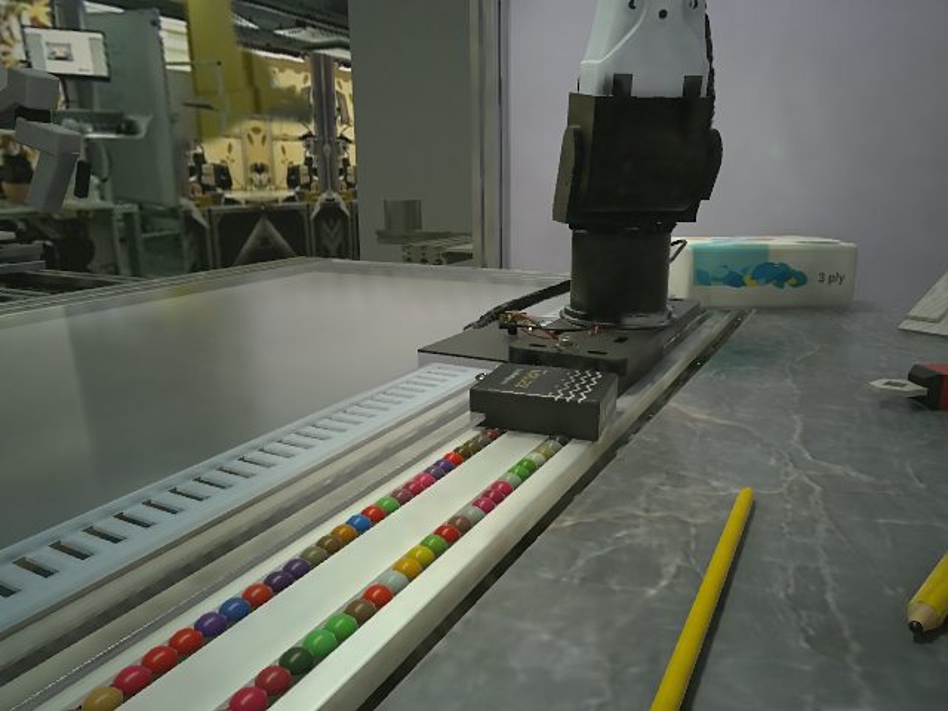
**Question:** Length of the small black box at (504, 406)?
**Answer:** 0.069 m

